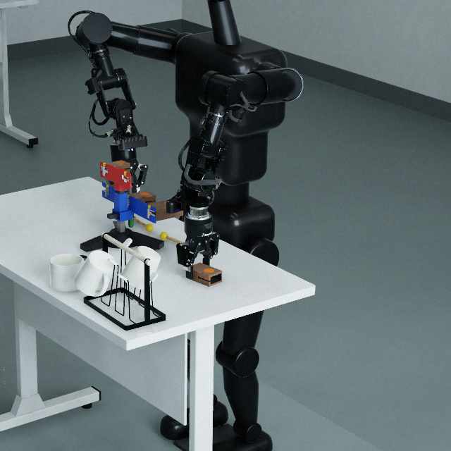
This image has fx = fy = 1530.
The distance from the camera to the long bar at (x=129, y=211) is 14ft.
